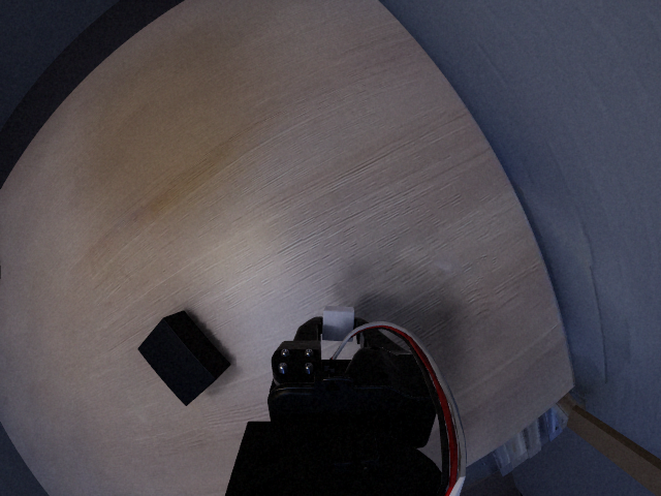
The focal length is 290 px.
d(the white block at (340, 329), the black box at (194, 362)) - 5 in.
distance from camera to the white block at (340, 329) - 7 in.
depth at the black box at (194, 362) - 8 in.
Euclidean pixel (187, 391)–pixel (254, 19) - 16 in.
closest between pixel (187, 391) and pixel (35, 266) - Pixel (187, 391).
